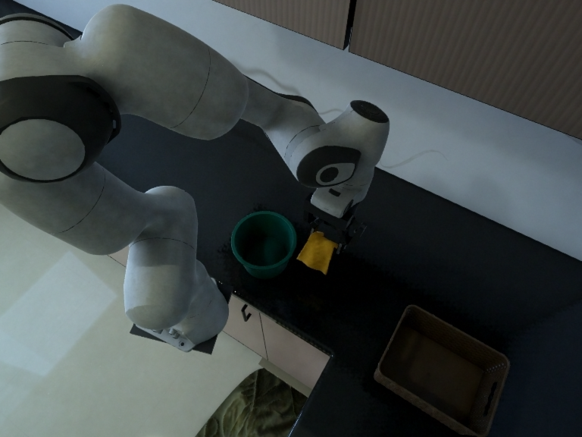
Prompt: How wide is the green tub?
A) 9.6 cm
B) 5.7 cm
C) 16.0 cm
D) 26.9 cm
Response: C)

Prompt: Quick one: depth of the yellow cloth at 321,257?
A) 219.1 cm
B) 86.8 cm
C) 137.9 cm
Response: B)

